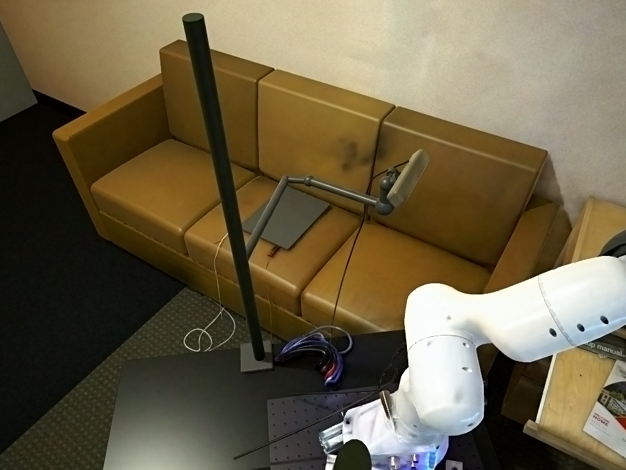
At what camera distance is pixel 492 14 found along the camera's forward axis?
4.875ft

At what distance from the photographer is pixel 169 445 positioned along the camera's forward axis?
3.600ft

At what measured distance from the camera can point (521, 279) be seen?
1.466 m

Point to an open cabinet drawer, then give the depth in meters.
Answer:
(572,371), 1.246 meters

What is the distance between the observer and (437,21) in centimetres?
159.6

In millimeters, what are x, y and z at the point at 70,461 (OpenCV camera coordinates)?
(-900, 840, 1799)

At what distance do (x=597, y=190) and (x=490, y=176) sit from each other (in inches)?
14.57

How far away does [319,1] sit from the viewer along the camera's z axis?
179.5cm

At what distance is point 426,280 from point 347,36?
3.177ft

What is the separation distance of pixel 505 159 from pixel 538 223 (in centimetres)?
24.8

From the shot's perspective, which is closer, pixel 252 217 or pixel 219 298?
pixel 252 217

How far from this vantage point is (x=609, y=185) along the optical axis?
1609mm

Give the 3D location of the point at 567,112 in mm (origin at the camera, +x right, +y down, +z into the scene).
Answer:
(826, -397, 1541)

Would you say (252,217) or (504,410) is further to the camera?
(252,217)

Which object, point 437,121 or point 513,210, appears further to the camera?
point 437,121

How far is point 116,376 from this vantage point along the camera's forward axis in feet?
6.671

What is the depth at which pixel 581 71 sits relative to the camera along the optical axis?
1.444m

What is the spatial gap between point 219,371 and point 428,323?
0.656 meters
